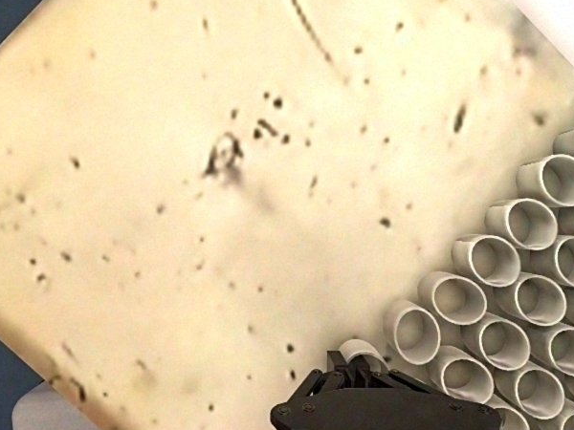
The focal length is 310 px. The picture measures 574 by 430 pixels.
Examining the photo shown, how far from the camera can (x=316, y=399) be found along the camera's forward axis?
0.412 ft

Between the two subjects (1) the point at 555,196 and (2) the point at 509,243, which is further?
(1) the point at 555,196

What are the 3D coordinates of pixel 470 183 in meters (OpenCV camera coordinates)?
(0.117, -0.019, 0.207)

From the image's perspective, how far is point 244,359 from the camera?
0.19 m

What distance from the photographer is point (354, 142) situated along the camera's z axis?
0.663ft

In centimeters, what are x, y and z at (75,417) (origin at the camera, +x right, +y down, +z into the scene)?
(-48.1, 46.1, 64.9)

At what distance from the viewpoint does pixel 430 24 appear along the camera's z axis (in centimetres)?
20.9

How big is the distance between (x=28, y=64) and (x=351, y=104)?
201mm

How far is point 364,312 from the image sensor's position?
0.20 metres

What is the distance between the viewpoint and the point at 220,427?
7.43 inches

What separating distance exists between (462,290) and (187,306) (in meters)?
0.18

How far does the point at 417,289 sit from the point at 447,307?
23mm

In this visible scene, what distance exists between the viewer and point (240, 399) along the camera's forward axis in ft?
0.62

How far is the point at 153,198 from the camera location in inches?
7.51

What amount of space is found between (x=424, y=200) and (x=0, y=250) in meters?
0.27

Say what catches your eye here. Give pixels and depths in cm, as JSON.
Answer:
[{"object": "grey ring", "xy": [426, 286], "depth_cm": 19.3}]
